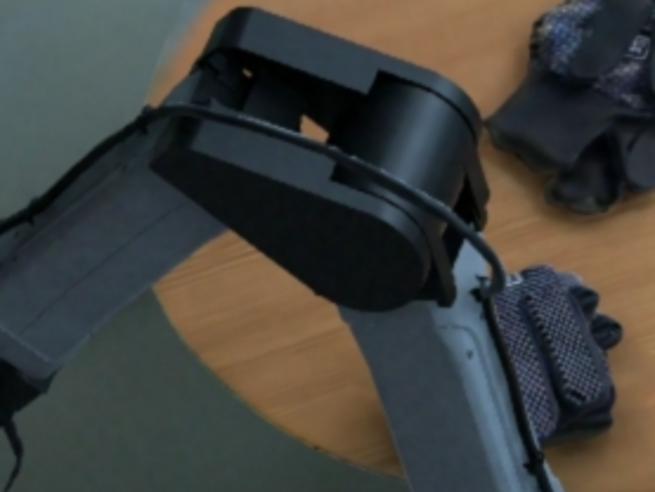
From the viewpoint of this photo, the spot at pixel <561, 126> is 261 cm away.
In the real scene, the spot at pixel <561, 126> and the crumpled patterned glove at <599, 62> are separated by 4 cm, point to point.
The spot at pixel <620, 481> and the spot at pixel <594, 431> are 3 cm apart.
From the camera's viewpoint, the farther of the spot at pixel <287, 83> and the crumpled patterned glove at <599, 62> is the crumpled patterned glove at <599, 62>.
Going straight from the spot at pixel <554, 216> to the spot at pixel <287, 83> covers 53 cm.
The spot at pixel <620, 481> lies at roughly 243 cm from the camera.
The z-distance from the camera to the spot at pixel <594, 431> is 245 cm.
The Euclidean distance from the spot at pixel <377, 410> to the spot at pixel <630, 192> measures 19 cm.
